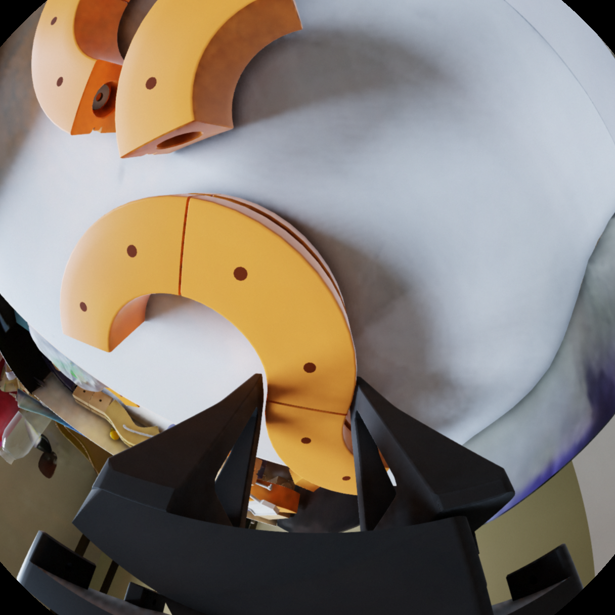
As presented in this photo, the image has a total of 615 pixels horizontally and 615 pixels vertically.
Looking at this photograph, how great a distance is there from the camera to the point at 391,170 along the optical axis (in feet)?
0.329

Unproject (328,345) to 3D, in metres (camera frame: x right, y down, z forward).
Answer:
(0.007, 0.013, 0.091)

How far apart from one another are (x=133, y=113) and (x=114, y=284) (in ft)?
0.203

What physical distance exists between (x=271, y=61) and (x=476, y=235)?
122 millimetres

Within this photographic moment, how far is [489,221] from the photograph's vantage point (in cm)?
10.8

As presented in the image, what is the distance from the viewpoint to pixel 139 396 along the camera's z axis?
15.1 centimetres

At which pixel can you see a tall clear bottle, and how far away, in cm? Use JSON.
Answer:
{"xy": [26, 433], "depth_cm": 35.3}

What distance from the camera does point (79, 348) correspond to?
0.137 metres

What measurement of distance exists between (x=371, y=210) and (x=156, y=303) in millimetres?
110

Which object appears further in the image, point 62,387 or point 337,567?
point 62,387

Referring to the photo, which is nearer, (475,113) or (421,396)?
(475,113)

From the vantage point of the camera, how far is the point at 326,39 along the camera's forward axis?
8.2 centimetres

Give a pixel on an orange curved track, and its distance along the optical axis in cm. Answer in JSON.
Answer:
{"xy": [184, 81], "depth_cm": 5.6}

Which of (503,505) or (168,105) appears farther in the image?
(168,105)

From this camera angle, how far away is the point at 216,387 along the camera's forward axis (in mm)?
144

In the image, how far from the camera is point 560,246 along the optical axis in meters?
0.119

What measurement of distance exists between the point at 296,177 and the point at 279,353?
6.8 centimetres

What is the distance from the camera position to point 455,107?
0.096 metres

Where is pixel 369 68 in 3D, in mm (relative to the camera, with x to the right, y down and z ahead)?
(28, -108, 88)
